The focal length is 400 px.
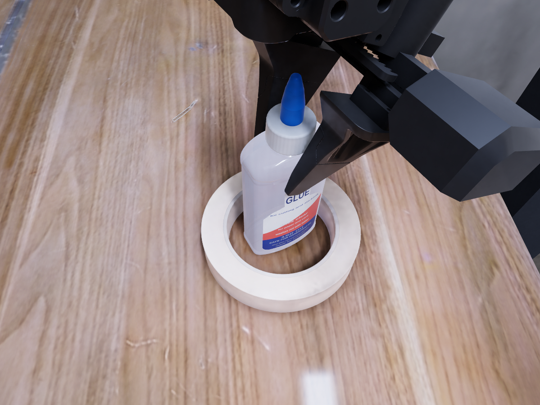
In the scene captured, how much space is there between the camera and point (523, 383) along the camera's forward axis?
0.849 feet

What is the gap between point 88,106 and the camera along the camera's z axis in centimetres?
39.7

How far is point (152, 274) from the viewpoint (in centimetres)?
29.7

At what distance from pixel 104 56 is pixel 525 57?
1.117 m

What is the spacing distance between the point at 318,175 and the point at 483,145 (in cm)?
10.2

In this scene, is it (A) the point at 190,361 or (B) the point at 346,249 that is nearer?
(A) the point at 190,361

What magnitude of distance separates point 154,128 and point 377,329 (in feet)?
0.867

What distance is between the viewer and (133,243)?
12.25 inches

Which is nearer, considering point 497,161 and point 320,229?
point 497,161

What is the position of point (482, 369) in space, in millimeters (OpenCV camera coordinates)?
(139, 110, 263)

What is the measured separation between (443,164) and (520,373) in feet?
0.684

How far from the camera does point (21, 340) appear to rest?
0.268m

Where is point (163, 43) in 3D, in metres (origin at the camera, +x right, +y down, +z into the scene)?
(-0.121, -0.180, 0.459)

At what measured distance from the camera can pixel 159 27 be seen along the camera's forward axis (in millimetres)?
476

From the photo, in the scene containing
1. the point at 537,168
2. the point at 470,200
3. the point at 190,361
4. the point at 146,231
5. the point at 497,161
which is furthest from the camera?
the point at 537,168

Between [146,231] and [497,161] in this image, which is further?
[146,231]

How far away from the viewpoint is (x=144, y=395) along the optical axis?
0.820ft

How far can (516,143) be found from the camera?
0.422 ft

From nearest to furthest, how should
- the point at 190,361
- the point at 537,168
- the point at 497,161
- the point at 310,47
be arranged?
the point at 497,161
the point at 310,47
the point at 190,361
the point at 537,168

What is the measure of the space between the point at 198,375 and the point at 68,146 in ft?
0.782

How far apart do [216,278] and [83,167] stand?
0.164m

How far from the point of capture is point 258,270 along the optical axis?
274mm

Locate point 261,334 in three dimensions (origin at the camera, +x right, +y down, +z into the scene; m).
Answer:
(-0.006, 0.090, 0.273)
